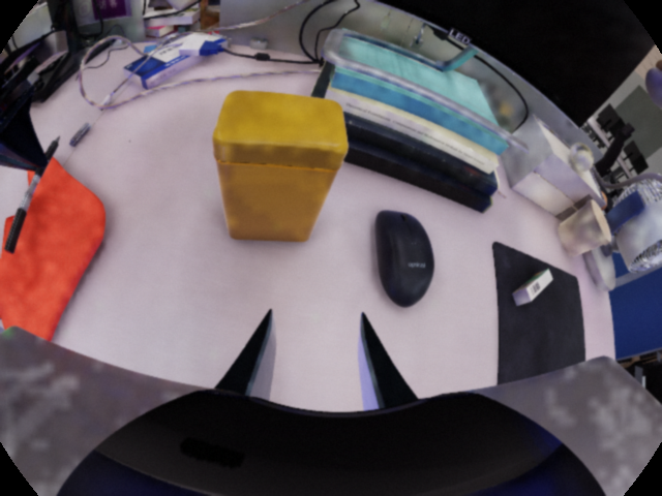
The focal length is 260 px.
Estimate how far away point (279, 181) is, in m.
0.170
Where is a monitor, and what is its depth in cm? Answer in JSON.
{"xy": [533, 42], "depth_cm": 18.6}
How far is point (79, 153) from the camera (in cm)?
22.7
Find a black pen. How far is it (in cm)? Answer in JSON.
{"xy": [50, 151], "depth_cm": 14.0}
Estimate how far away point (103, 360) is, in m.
0.164
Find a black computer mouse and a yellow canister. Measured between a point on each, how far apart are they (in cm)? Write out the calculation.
Black computer mouse: at (401, 274), depth ≈ 23.9 cm
Yellow canister: at (268, 204), depth ≈ 19.4 cm
Gap in the image plane ≈ 12.7 cm
Depth gap = 23.9 - 19.4 = 4.5 cm
Total distance = √(gap in the image plane² + depth gap²) = √(12.7² + 4.5²) = 13.5 cm
